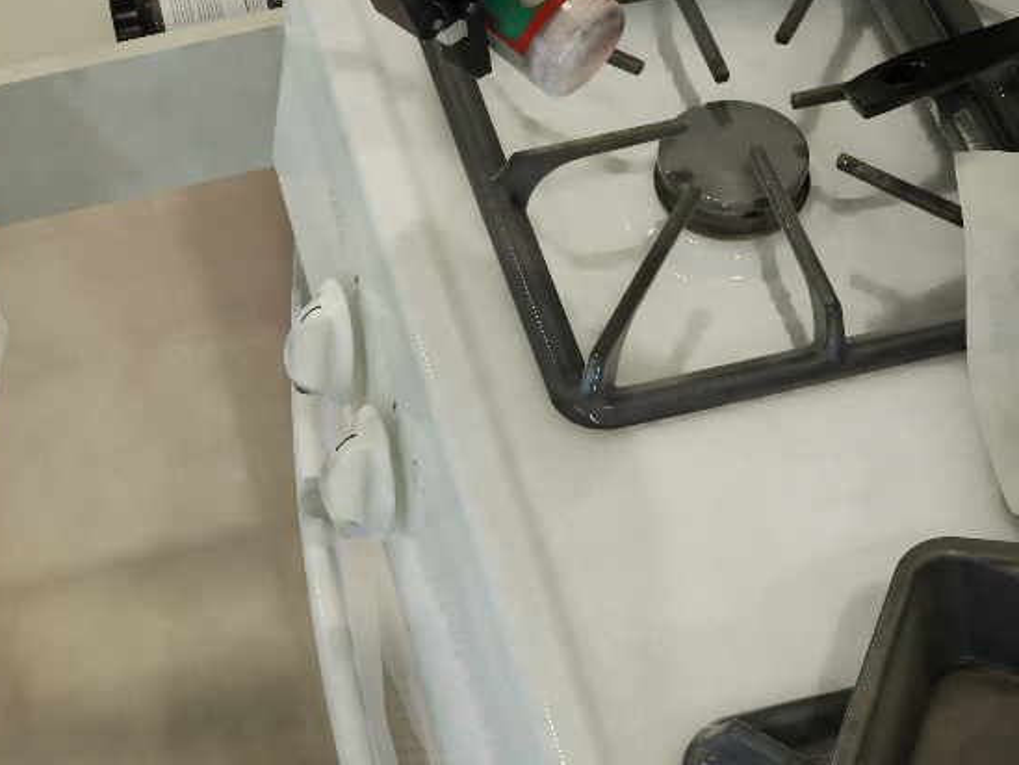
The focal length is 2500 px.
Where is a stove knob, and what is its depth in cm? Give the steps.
Position in the image: (372, 485)
Endpoints: (357, 414), (357, 526)
Size in the image = 526 - 414 = 112 px
Actual size ≈ 5.2 cm
Depth = focal length × actual size / size in the image = 2500 × 5.2 / 112 = 116.1 cm
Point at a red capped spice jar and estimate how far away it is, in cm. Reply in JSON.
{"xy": [554, 15], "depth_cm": 95.2}
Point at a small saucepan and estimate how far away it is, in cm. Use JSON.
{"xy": [945, 62], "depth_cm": 104.0}
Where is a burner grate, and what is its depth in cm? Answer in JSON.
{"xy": [587, 403], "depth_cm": 101.8}
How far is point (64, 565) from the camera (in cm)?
208.5
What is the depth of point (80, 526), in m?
2.109
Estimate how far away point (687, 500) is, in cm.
100.0
